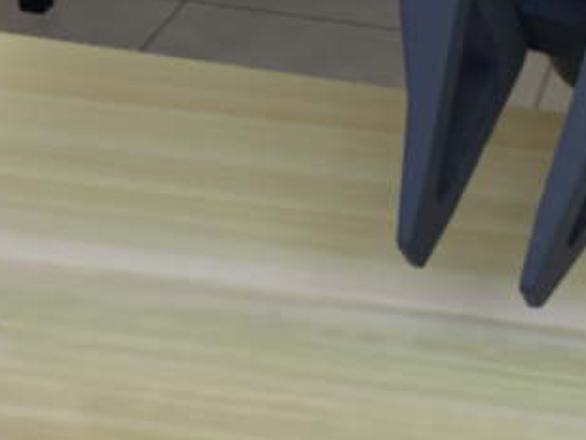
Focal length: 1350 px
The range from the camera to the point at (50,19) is 87.2 inches.
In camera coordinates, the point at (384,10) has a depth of 87.2 inches.
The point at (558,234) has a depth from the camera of 11.5 inches.
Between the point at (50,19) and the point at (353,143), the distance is 71.0 inches.
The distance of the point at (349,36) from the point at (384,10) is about 4.2 inches.
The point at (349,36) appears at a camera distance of 84.4 inches.
